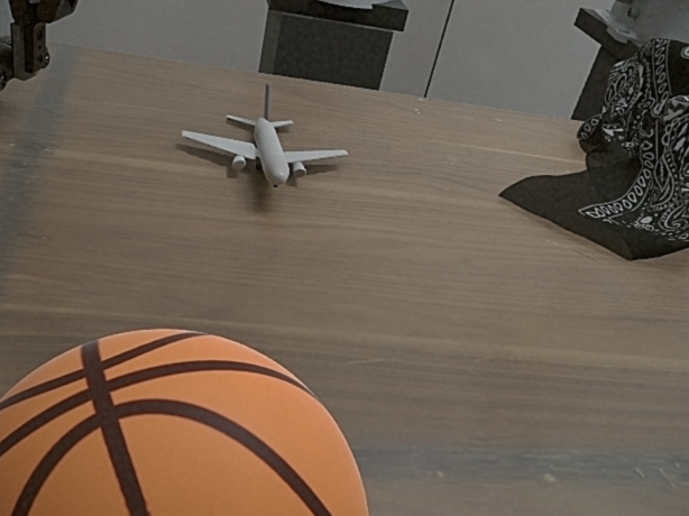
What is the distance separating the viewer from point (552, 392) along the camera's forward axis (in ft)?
1.295

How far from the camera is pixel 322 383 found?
0.360m

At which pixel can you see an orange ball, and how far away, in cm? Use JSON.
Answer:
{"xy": [193, 497], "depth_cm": 15.5}

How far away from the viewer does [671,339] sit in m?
0.466

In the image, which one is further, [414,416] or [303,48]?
[303,48]

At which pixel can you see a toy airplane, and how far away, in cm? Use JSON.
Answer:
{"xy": [265, 130], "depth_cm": 55.1}

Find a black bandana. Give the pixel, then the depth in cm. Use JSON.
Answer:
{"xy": [657, 199], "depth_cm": 60.7}

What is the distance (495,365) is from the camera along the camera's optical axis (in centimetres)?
40.4

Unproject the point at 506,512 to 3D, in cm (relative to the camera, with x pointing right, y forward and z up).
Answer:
(6.9, 31.6, -10.8)

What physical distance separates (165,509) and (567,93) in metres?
1.653

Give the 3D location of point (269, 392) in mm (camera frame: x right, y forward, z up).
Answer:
(-19, 184, -34)

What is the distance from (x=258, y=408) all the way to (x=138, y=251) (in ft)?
0.867

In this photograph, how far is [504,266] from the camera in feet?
1.634

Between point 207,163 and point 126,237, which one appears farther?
point 207,163

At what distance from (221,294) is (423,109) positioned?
38.5 centimetres

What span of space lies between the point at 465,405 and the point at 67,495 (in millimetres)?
248

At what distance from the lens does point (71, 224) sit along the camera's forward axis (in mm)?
427

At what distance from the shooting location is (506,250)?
0.517 metres

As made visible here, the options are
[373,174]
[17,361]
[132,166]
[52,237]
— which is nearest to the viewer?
[17,361]

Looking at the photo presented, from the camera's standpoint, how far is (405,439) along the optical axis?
13.39 inches
